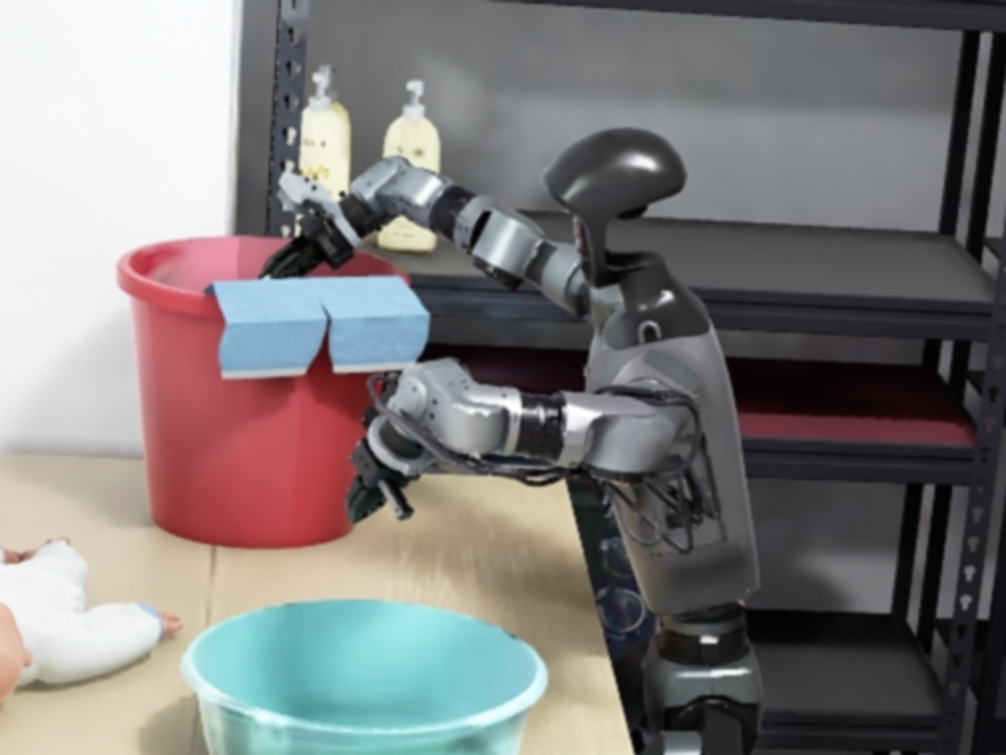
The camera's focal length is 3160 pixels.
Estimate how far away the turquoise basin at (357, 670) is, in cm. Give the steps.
Real size ≈ 28.9 cm
Edges: (201, 709), (529, 709)
Apparent size = 529 - 201 = 328 px
Depth = focal length · real size / apparent size = 3160 · 28.9 / 328 = 278.4 cm
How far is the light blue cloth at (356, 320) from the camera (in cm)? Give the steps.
Real size ≈ 22.8 cm
Edges: (225, 328), (430, 317)
Apparent size = √((430 - 225)² + (328 - 317)²) = 205 px
Depth = focal length · real size / apparent size = 3160 · 22.8 / 205 = 351.5 cm
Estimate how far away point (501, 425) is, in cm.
277.6
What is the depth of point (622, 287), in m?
3.096
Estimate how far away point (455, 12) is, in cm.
410.4
